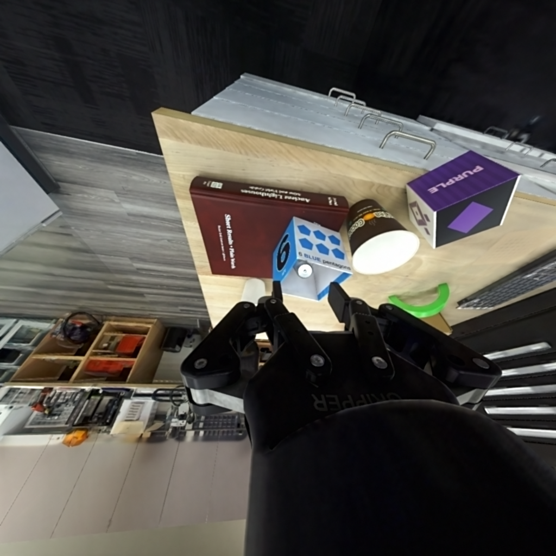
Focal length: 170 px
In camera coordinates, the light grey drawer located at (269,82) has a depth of 62 cm.
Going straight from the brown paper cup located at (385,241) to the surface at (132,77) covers 125 cm.
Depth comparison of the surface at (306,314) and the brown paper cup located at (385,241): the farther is the surface at (306,314).
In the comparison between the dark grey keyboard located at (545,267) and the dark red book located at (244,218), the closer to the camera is the dark red book.
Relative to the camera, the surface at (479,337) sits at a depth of 66 cm.
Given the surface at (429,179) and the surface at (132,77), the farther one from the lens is the surface at (132,77).
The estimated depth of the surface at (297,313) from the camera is 65 cm.
